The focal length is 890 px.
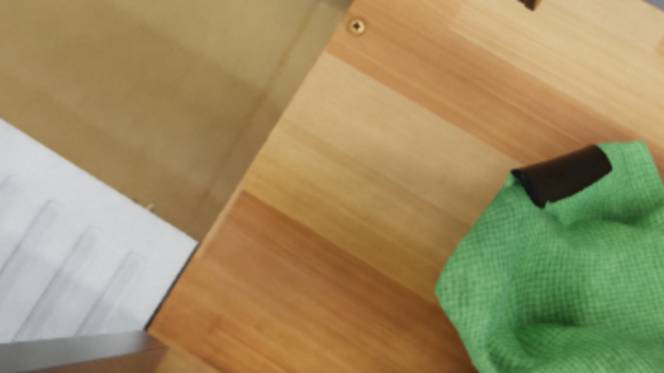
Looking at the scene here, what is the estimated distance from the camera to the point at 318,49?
1.388 ft

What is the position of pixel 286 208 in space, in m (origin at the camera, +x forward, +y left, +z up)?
(0.324, 0.017, -0.008)

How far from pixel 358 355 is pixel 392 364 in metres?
0.012

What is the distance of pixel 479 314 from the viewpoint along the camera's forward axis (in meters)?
0.257

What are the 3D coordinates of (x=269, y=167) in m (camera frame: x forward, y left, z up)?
(0.327, 0.023, 0.007)

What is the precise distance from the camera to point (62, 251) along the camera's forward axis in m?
0.326

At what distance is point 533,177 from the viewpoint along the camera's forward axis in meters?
0.273

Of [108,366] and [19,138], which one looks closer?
[108,366]

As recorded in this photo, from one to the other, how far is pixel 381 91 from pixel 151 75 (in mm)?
150

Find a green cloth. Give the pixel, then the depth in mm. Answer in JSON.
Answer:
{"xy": [577, 264], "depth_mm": 283}

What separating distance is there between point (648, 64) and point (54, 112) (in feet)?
0.905

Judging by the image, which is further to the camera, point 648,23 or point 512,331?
point 648,23

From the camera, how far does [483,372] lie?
10.02 inches

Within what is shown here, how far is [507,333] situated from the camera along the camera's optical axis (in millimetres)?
270

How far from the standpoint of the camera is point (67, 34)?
0.440m

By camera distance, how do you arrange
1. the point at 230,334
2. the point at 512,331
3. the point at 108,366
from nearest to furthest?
the point at 108,366
the point at 512,331
the point at 230,334

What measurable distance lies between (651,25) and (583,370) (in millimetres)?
146

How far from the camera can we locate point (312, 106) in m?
0.331
